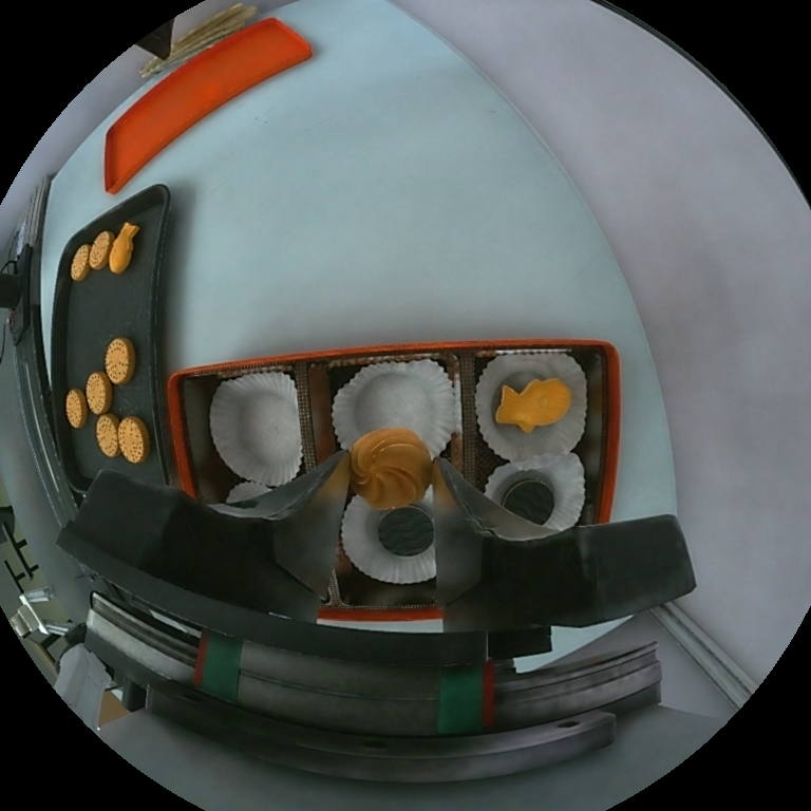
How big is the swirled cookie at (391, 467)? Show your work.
Real span ≈ 3.9 cm
Opposite edges: (349, 474), (432, 462)
Span in the image = √((432 - 349)² + (474 - 462)²) = 84 px
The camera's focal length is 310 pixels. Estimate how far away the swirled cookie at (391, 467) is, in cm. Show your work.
Distance from the camera = focal length · real span / span in the image = 310 · 3.9 / 84 = 14.4 cm
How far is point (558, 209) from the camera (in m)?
0.220
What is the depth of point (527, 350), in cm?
18.9
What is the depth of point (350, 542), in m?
0.234
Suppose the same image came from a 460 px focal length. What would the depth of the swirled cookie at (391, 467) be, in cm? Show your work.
Distance from the camera = focal length · real span / span in the image = 460 · 3.9 / 84 = 21.4 cm
